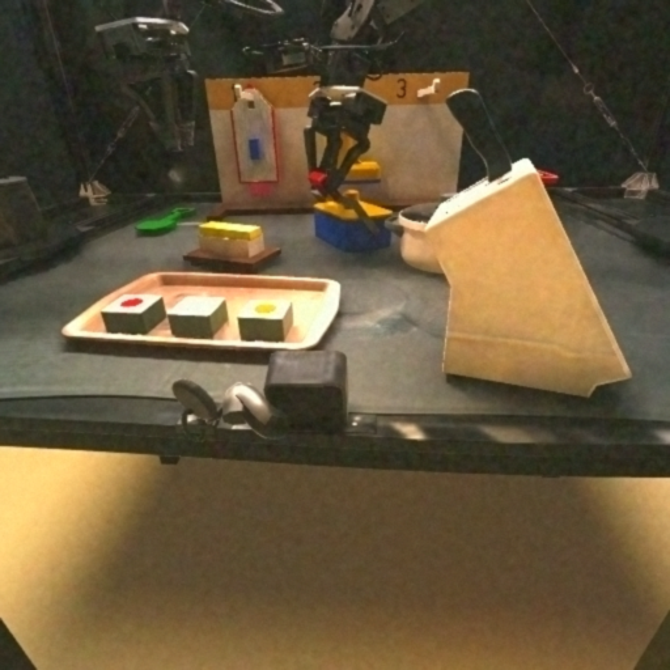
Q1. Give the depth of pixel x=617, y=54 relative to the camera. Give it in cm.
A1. 76.6cm

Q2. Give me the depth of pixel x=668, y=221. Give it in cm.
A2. 54.2cm

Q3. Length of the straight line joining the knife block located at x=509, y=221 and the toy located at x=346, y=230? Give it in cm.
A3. 33.5cm

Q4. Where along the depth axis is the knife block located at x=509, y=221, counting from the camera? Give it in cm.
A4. 22.8cm

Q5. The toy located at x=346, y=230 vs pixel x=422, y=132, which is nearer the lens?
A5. the toy located at x=346, y=230

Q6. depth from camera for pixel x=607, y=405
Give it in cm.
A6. 25.7cm

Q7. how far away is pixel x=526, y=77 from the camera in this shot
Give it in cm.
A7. 79.3cm

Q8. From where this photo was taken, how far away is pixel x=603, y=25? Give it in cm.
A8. 74.8cm

